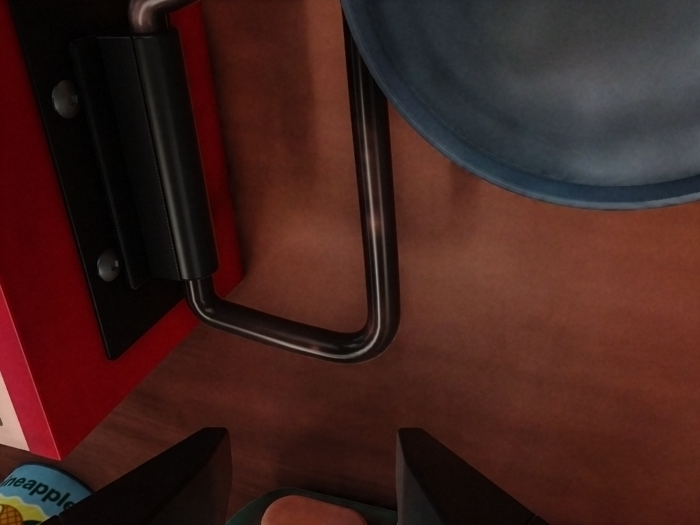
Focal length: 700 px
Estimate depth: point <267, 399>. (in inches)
9.9 in.

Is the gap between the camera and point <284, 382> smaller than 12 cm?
No.

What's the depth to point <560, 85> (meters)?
0.090 m.

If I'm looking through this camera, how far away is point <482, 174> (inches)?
3.7 in.

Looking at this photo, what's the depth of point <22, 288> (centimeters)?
14.2 cm.

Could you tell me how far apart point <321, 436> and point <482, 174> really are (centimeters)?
17.5 cm.

